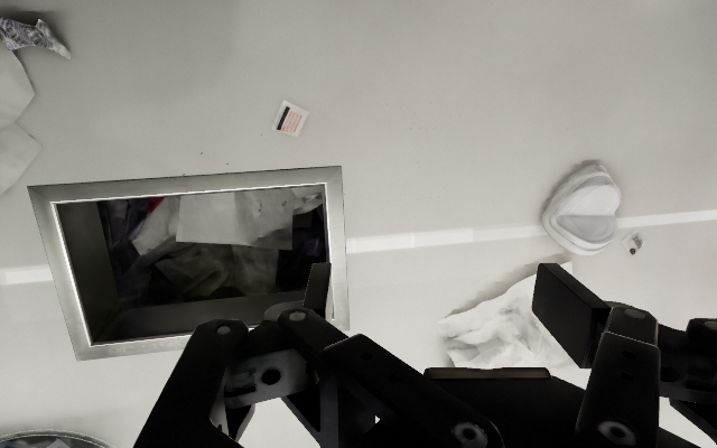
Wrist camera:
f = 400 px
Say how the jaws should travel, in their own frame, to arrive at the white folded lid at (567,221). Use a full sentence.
Move the gripper 20 centimeters right, 6 centimeters down and 26 centimeters forward.
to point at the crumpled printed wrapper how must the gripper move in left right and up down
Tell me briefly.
The move is 29 centimeters left and 11 centimeters up.
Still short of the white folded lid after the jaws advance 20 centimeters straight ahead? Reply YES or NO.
YES.
